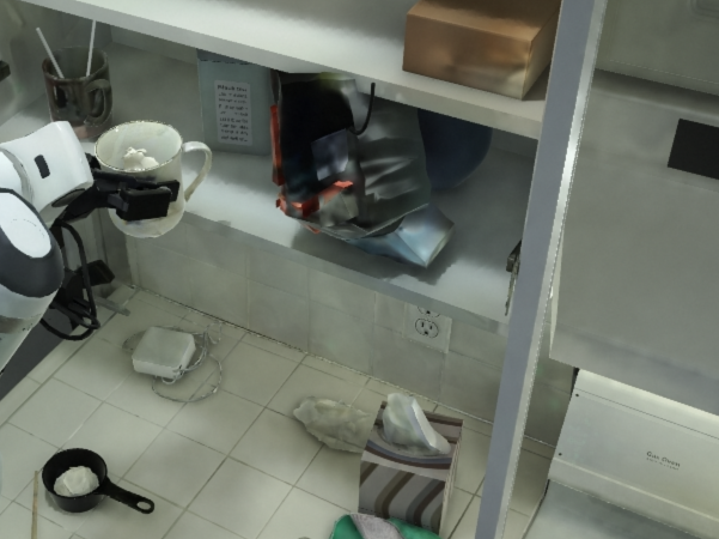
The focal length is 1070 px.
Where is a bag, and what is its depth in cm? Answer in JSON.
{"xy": [327, 173], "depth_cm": 105.7}
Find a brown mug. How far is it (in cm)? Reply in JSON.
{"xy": [79, 103], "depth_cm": 131.1}
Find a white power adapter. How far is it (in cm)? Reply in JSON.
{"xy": [169, 361], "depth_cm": 167.1}
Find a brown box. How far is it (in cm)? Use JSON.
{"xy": [471, 49], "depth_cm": 94.1}
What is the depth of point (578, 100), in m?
0.48
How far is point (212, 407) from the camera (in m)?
1.64
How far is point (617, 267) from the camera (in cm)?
81.6
